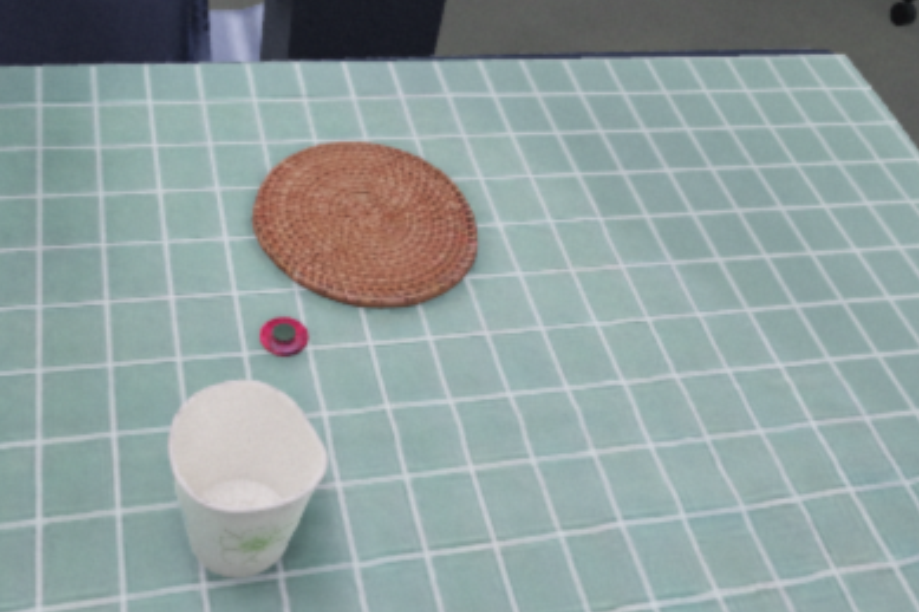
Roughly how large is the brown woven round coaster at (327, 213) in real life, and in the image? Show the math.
Real span ≈ 15.2 cm
Edge pixels: (252, 225), (477, 225)
Span in pixels = 477 - 252 = 225 px
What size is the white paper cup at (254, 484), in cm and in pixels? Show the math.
Real span ≈ 9.4 cm
Edge pixels: (224, 382), (276, 559)
Span in pixels = √((276 - 224)² + (559 - 382)²) = 184 px
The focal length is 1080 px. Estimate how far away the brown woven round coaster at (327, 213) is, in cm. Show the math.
Distance = focal length × real span / span in pixels = 1080 × 15.2 / 225 = 73.0 cm
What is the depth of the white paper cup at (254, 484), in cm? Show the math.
Distance = focal length × real span / span in pixels = 1080 × 9.4 / 184 = 55.2 cm
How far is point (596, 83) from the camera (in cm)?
89.5
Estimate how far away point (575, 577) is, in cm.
57.3
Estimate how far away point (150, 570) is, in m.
0.540
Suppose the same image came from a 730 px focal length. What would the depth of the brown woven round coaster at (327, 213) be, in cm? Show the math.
Distance = focal length × real span / span in pixels = 730 × 15.2 / 225 = 49.3 cm
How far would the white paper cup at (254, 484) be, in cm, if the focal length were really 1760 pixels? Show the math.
Distance = focal length × real span / span in pixels = 1760 × 9.4 / 184 = 89.9 cm
